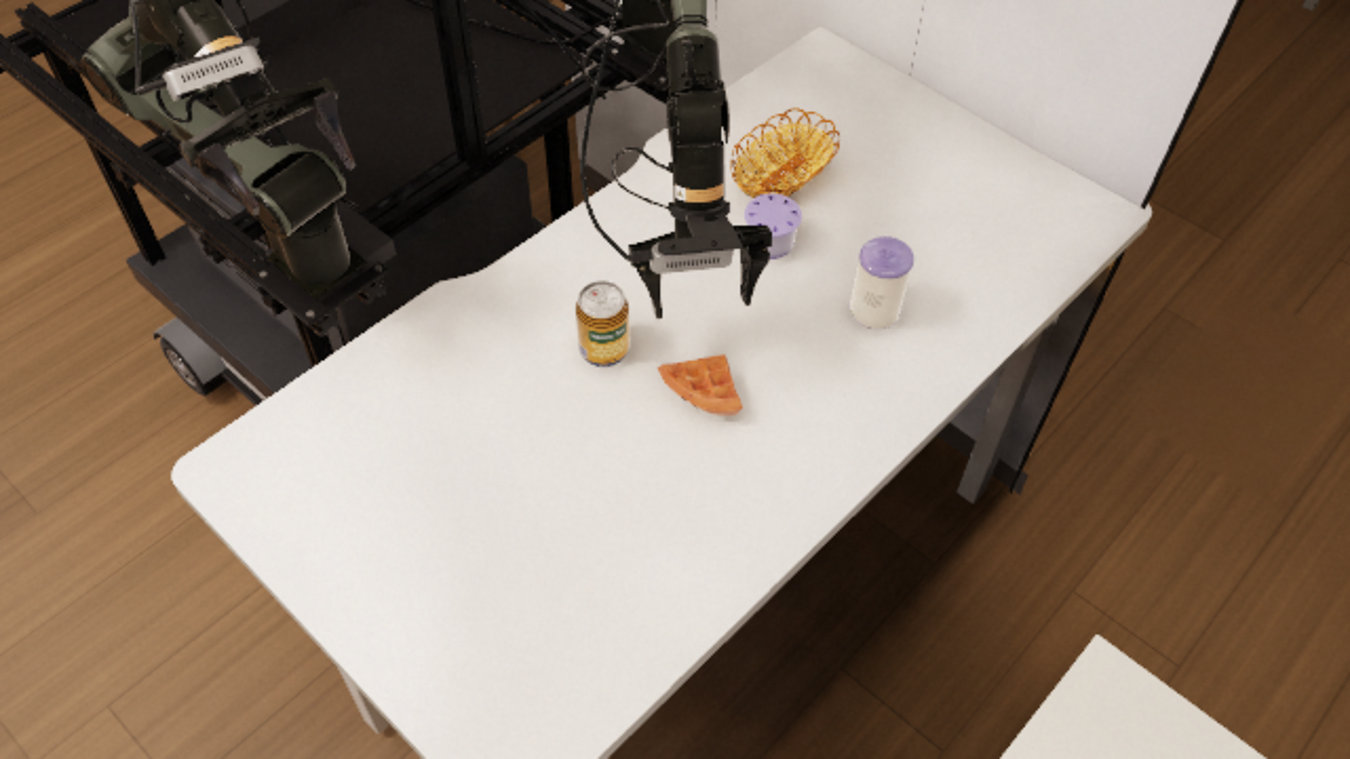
- breadth of the yellow brown drink can @ (598, 340): 0.2 ft.
- longest side of the yellow brown drink can @ (598, 340): 0.3 ft.
- the reddish brown waffle depth: 4.6 ft.
- deeper of the yellow brown drink can @ (598, 340) and the yellow wicker basket: The yellow wicker basket.
- range to the tall cream canister @ (884, 302): 4.8 ft.
